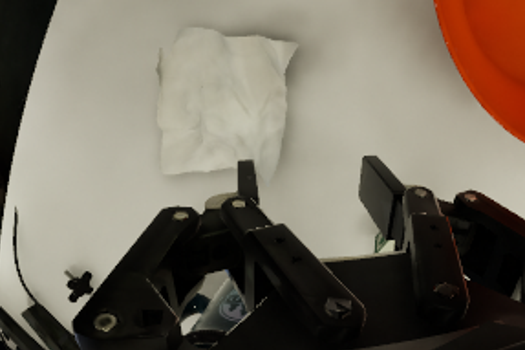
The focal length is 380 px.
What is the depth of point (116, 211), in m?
0.36
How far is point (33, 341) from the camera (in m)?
0.55
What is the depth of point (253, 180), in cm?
14.5
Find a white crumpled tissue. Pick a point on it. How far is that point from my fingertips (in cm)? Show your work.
Where the fingertips would meet: at (306, 175), depth ~ 17.2 cm
White crumpled tissue: at (216, 132), depth ~ 28.6 cm
Forward = object depth - fingertip depth = 28.6 - 17.2 = 11.4 cm
Right of the fingertips ~ -4.9 cm
Down from the fingertips ~ -2.6 cm
Total distance = sqrt(forward**2 + right**2 + down**2) = sqrt(11.4**2 + (-4.9)**2 + (-2.6)**2) = 12.7 cm
